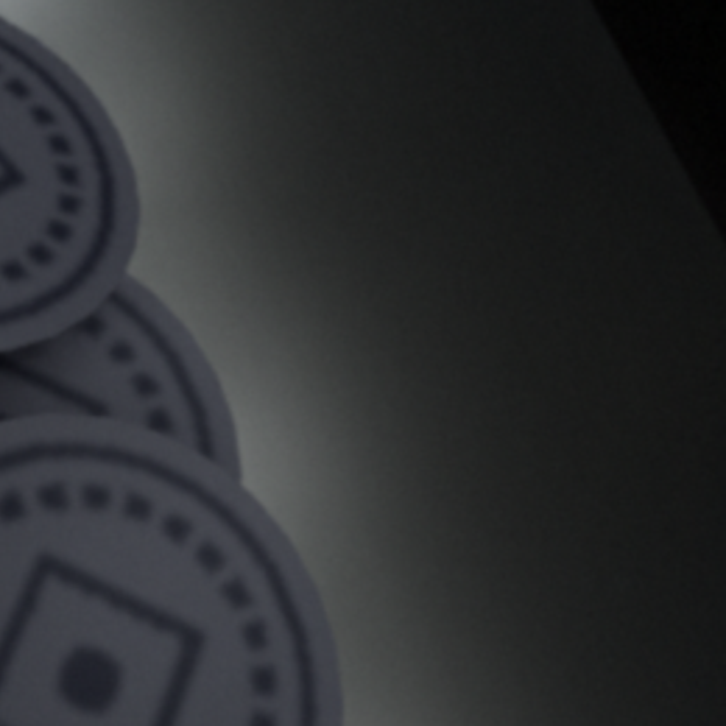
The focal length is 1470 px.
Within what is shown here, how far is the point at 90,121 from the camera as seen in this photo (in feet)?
0.553

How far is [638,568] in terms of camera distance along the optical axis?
0.179 m

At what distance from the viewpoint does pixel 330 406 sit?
171mm

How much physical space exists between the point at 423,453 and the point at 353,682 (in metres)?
0.031

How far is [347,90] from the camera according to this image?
20.1cm

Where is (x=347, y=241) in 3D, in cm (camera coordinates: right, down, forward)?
(-0.2, -1.5, 18.6)

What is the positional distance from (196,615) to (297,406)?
0.033 meters

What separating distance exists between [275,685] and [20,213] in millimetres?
56

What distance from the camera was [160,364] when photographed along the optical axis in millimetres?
157

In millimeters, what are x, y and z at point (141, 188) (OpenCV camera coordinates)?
(-27, -21, 175)

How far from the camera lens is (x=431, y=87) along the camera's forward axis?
0.686ft

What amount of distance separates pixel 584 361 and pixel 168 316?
0.197 ft

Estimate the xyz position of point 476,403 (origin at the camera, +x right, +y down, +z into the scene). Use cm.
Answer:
(1.4, 0.5, 18.1)

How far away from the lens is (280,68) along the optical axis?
0.647 ft

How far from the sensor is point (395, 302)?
184 mm

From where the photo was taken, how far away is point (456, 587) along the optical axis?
165 mm
